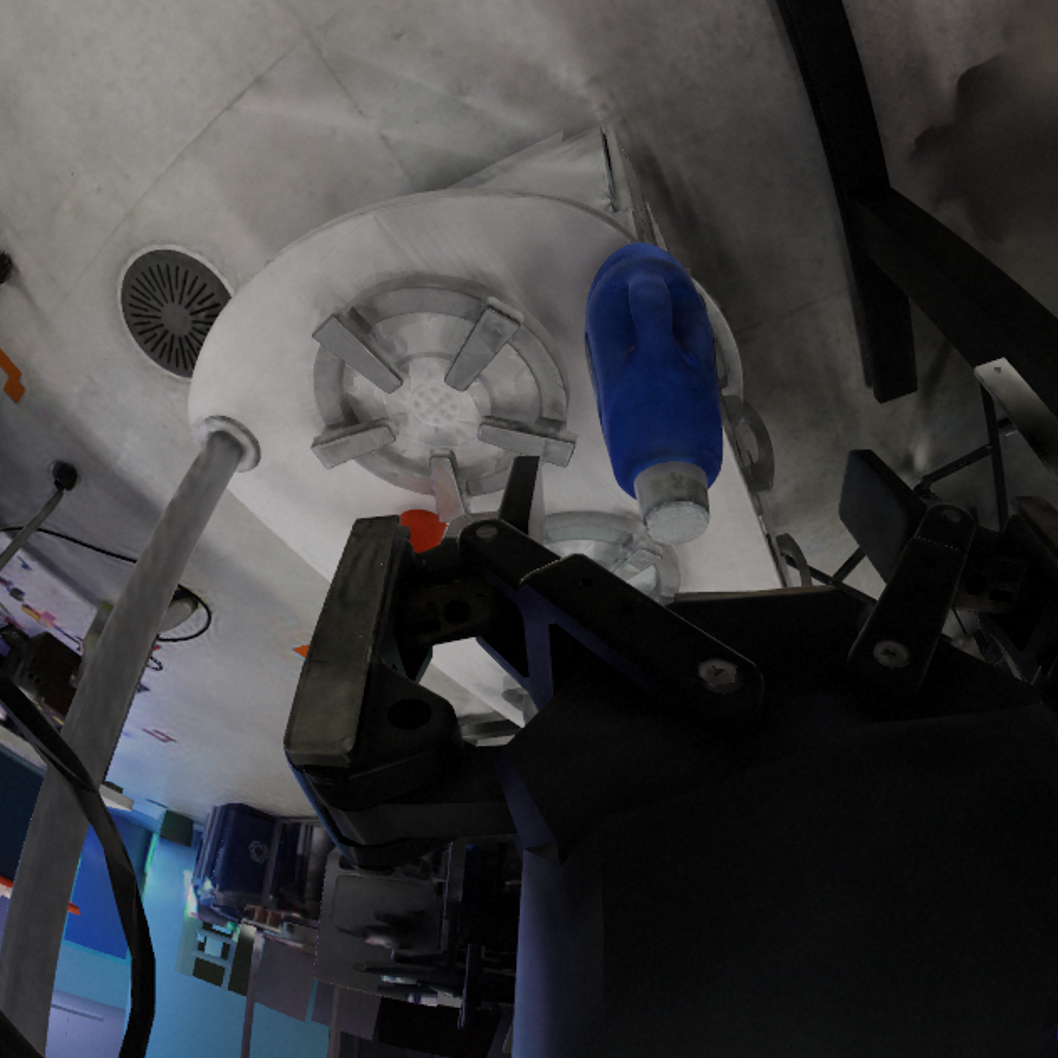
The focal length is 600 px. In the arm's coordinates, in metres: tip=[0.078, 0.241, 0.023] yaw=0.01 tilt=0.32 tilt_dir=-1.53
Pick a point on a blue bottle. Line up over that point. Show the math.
Blue bottle: pixel (666, 336)
Spot straight below the gripper: (686, 451)
Offset right in the image ≈ -0.004 m
Offset up in the image ≈ 0.020 m
Image right, in the arm's axes = (cos(yaw), sin(yaw)) = (cos(0.01), sin(0.01)) = (1.000, 0.010)
Image up, in the arm's axes = (-sin(yaw), cos(yaw)) = (-0.010, 1.000)
Move = offset right * image right + offset up * image up = -0.004 * (1.000, 0.010) + 0.020 * (-0.010, 1.000) = (-0.004, 0.020) m
Goal = tip + move = (0.078, 0.241) + (-0.004, 0.020) = (0.074, 0.261) m
Distance to move = sqrt((-0.004)^2 + 0.020^2) = 0.02040 m
Already lined up (within 0.02 m)? 0.02040 >= 0.02, so no
